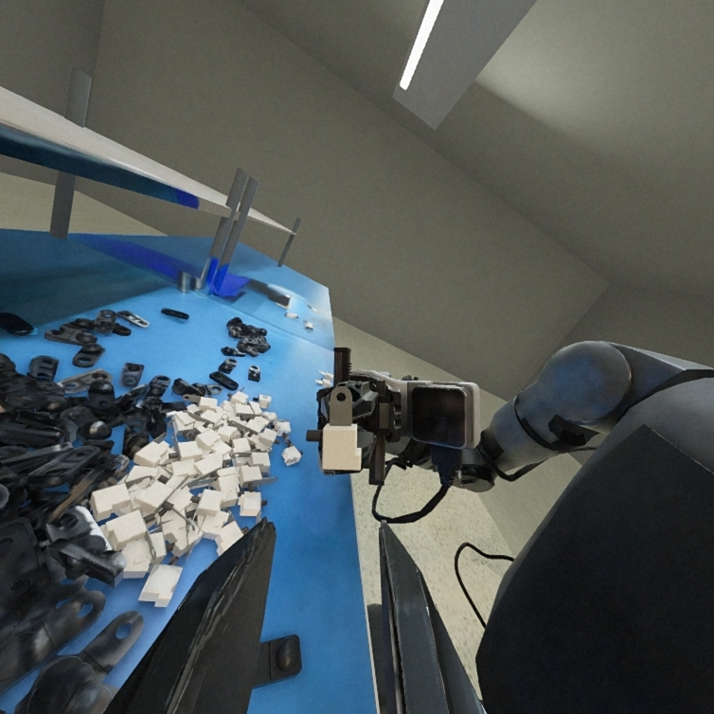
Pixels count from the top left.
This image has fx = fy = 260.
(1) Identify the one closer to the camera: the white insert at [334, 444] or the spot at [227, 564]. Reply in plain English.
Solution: I'd say the spot at [227, 564].
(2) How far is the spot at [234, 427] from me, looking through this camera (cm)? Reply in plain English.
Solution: Its depth is about 31.0 cm.
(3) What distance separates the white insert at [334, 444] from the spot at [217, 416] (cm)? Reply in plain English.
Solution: Around 25.3 cm, point to point.
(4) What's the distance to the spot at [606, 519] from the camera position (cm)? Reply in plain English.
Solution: Approximately 14.0 cm.
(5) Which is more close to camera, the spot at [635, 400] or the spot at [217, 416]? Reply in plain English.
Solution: The spot at [635, 400] is in front.
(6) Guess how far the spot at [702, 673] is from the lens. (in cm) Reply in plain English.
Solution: The camera is 9.4 cm from the spot at [702, 673].
